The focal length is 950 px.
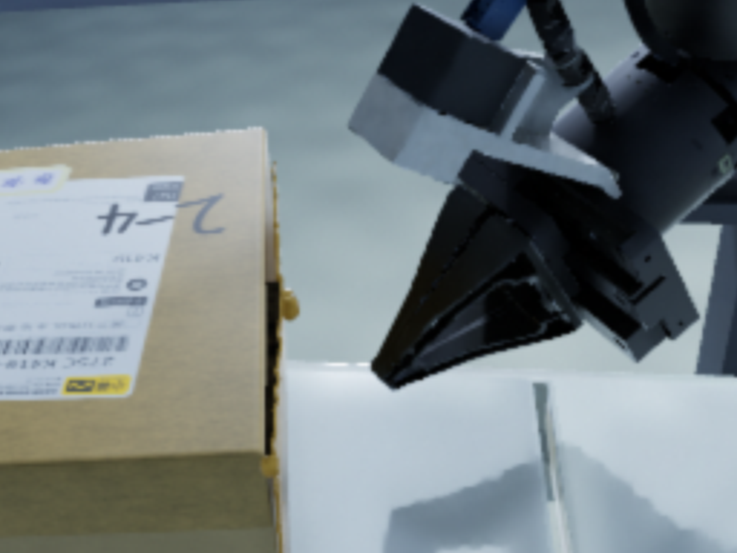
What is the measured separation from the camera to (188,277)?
1.000 feet

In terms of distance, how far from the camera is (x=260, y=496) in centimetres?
24.8

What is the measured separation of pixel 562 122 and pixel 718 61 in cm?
5.4

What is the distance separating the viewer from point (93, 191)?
1.165 feet

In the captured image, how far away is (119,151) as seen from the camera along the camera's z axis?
38.4 centimetres

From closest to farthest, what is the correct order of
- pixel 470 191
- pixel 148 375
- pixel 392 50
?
1. pixel 148 375
2. pixel 392 50
3. pixel 470 191

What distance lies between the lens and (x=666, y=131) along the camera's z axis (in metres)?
0.349

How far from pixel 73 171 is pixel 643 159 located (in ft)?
0.700

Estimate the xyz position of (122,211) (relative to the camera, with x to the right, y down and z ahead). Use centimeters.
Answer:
(-9.2, -2.4, 34.2)

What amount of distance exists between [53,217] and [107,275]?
0.163ft

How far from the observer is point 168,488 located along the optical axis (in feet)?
0.799

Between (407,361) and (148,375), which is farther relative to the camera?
(407,361)

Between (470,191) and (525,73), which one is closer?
(525,73)

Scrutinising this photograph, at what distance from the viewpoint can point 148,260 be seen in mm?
314

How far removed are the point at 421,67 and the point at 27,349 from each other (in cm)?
14.7

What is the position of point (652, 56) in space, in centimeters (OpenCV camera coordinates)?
(9.9, -8.0, 36.4)

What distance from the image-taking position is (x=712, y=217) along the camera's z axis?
523mm
